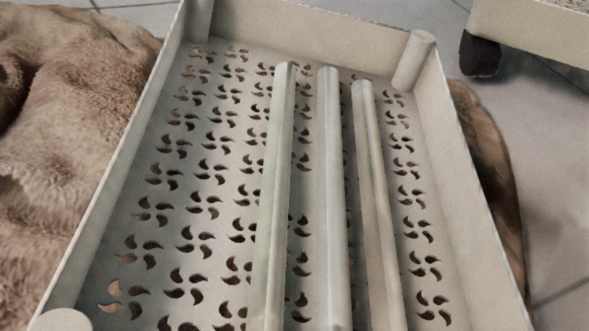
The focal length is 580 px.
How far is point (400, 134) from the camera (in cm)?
40.5
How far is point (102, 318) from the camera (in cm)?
23.7
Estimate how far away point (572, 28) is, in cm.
47.8
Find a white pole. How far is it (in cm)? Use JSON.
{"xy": [380, 271], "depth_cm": 27.7}
